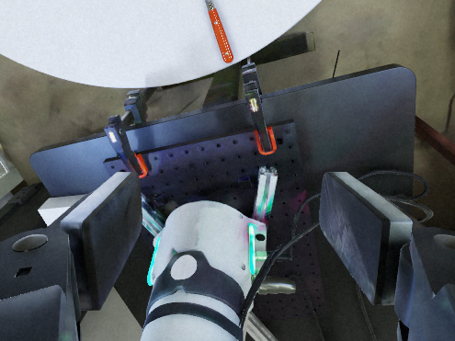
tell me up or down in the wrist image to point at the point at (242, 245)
Down

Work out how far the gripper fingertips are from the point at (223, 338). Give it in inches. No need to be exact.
10 inches

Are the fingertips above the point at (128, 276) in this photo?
Yes

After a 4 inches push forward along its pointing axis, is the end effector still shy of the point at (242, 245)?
Yes

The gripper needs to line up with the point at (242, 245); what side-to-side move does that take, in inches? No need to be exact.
1 inch right

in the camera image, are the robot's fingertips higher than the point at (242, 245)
Yes

